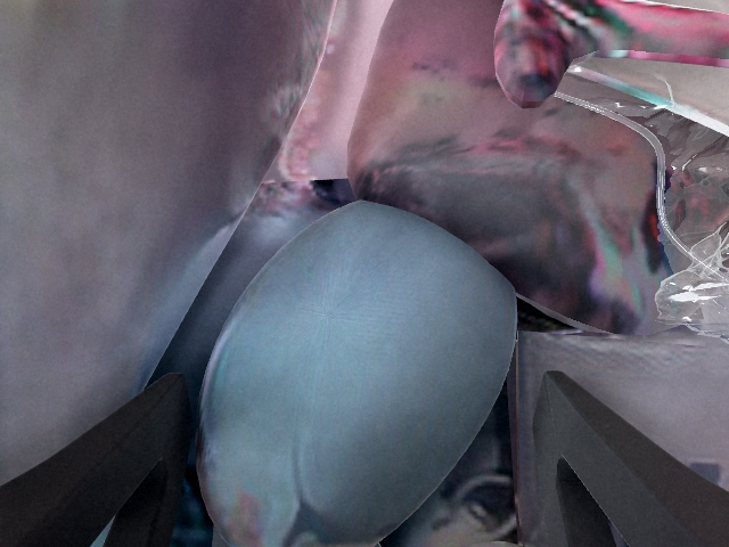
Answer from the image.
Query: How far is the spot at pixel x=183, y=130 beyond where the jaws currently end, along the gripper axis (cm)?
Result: 0.5
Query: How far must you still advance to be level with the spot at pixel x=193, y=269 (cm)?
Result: 0.9
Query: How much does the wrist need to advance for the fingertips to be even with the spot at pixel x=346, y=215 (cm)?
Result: 2.3
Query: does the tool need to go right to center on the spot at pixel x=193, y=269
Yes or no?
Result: No.
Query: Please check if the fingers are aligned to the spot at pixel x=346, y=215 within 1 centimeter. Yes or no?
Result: No.
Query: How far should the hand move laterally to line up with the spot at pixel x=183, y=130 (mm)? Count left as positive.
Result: 26
